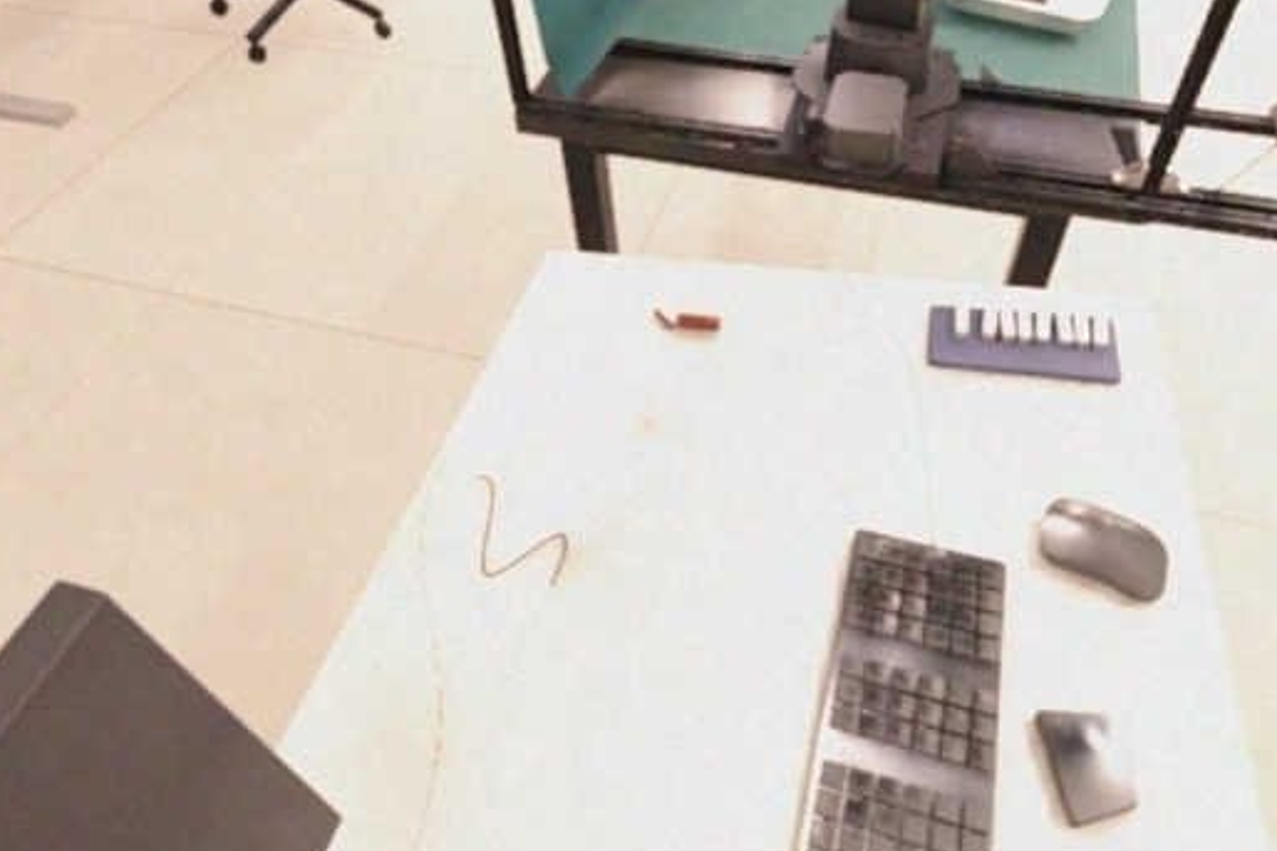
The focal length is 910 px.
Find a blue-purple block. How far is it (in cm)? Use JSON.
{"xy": [1045, 358], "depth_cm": 87.0}
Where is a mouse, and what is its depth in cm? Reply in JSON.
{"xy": [1084, 544], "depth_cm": 71.2}
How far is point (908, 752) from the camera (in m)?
0.628
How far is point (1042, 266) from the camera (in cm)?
116.2
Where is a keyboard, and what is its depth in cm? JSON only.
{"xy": [891, 797], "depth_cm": 60.4}
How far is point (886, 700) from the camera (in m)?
0.653
